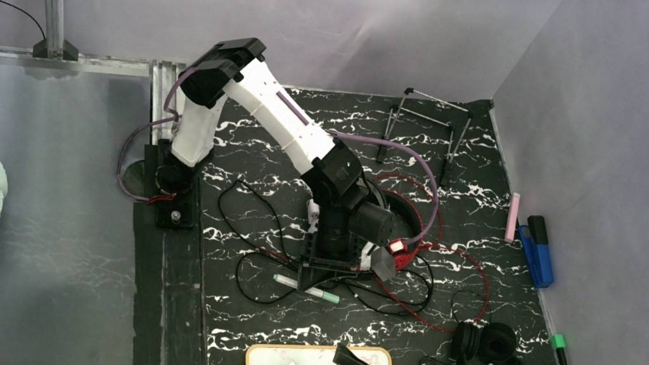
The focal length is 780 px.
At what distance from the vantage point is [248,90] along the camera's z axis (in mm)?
1150

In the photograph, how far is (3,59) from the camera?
62.33 inches

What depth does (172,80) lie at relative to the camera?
168.1 cm

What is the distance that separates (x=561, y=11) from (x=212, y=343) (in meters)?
0.988

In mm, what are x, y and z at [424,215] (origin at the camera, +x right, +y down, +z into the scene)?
(215, 70, 1662)

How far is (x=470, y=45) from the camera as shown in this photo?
1.750 m

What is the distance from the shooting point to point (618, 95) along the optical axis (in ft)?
4.735

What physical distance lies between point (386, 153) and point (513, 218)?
1.021 ft

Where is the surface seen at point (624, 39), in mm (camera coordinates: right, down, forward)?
(554, -264, 1435)

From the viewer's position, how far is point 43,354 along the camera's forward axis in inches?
51.37

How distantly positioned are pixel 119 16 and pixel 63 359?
68.5 centimetres

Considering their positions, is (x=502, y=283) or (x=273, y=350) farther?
(x=502, y=283)

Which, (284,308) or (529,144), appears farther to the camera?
(529,144)

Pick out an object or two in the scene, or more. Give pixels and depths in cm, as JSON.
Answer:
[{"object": "black headphones", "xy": [500, 341], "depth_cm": 148.3}, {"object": "pink stick", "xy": [507, 236], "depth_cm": 167.3}, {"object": "headphone cable", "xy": [257, 301], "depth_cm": 145.2}, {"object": "small wire easel", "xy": [445, 170], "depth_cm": 171.6}]

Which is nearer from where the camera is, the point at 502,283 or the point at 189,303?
the point at 189,303

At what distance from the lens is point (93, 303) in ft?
4.501

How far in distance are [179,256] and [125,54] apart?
48.8cm

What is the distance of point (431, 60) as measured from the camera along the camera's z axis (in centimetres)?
178.6
